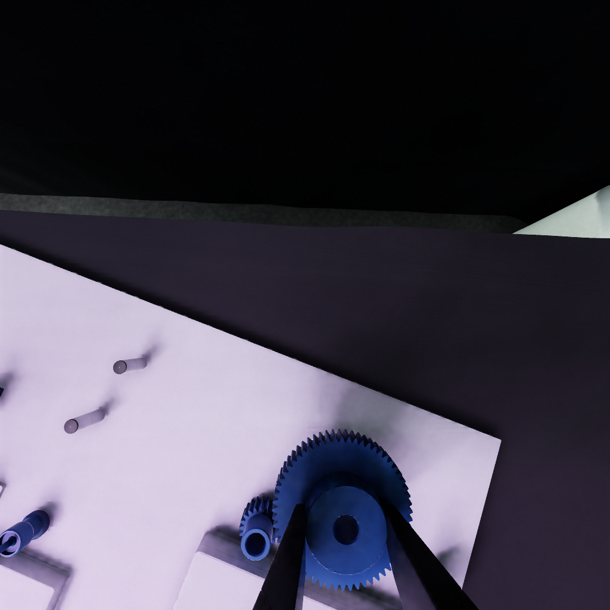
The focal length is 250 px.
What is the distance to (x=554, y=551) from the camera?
154mm

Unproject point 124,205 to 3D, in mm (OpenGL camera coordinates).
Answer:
(-780, 429, -1071)

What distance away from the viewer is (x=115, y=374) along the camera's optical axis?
0.158 meters

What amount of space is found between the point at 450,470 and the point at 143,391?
197mm

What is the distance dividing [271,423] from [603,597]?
0.228 meters

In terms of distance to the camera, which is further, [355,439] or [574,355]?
[574,355]

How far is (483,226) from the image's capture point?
107.4 cm

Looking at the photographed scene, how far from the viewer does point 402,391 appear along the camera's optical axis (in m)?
0.165

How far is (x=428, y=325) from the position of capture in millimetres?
170

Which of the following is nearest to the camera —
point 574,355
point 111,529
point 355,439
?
point 355,439

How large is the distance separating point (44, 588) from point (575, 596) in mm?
308

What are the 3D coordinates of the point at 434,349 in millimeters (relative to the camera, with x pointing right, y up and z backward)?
(88, -31, -168)

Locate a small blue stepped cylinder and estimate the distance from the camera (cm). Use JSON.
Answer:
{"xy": [39, 520], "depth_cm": 14.3}

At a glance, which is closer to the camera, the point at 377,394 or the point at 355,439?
the point at 355,439

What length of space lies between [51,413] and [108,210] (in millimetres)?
1239

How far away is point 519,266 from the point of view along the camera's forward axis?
0.577ft

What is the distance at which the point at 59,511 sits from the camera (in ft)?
0.484

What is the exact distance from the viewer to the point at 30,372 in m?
0.157
